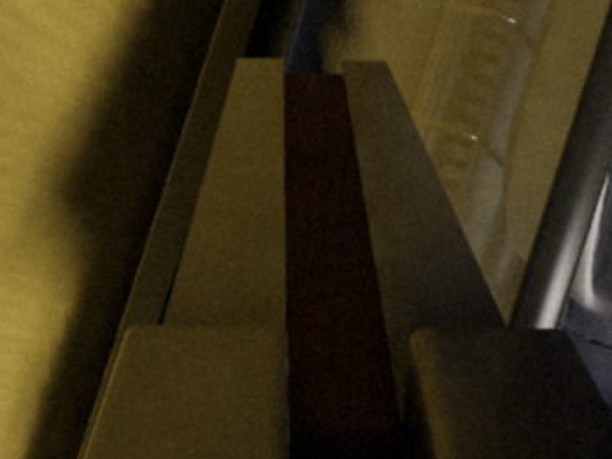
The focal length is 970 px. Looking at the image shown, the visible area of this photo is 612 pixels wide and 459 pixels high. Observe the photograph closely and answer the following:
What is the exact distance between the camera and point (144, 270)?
0.212 metres

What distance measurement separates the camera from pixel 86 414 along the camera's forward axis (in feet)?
0.788

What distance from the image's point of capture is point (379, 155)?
0.210 ft

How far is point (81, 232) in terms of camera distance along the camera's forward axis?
22.1 centimetres

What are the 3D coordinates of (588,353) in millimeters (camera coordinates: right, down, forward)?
(120, 52, 409)

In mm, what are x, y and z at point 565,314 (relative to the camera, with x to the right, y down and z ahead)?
(82, 27, 304)

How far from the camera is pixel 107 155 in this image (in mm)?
223

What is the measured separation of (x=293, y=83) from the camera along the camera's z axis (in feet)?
0.254

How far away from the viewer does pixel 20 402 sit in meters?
0.217

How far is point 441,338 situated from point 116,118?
7.66 inches

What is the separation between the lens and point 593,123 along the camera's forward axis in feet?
0.228

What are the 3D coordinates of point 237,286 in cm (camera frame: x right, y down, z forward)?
(-0.3, 0.3, 4.9)

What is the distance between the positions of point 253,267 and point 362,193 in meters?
0.011

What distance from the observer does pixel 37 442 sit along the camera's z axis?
226 mm

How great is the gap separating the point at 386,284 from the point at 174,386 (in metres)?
0.018
